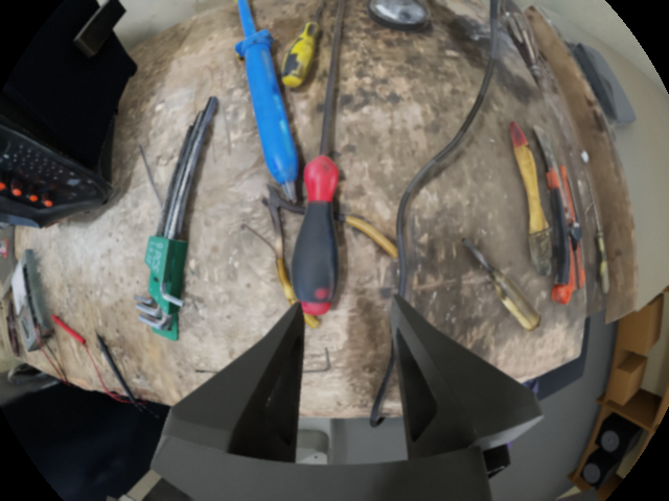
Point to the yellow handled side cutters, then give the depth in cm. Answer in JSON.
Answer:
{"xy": [284, 283], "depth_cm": 19.3}

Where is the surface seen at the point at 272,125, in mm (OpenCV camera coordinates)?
(-49, -98, 179)

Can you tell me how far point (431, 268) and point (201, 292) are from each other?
0.655ft

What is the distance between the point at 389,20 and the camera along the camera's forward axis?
192mm

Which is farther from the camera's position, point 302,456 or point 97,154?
point 302,456

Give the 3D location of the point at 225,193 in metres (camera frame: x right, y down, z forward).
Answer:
(-0.097, -0.050, 0.207)

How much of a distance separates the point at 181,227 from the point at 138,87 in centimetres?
24.2

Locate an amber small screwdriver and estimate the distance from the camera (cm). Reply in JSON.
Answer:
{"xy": [518, 312], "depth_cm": 17.3}

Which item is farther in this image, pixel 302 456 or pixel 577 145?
pixel 302 456

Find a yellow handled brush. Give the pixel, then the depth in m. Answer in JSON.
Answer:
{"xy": [523, 149], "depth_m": 0.183}

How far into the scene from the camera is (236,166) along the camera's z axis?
207 millimetres

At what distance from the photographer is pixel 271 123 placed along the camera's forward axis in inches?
7.05

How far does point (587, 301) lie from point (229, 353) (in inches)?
16.05

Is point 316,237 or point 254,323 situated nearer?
point 316,237

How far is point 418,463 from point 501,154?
0.827ft

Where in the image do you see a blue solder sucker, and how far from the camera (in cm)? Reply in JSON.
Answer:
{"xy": [262, 90], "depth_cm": 18.0}

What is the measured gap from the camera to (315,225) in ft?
0.563

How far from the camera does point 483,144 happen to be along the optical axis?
195 mm

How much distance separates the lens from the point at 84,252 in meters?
0.216

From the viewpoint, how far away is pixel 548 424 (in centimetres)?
89.3

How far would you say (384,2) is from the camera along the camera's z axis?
0.197 m

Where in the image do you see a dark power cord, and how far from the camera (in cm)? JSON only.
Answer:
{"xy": [400, 252], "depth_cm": 17.5}
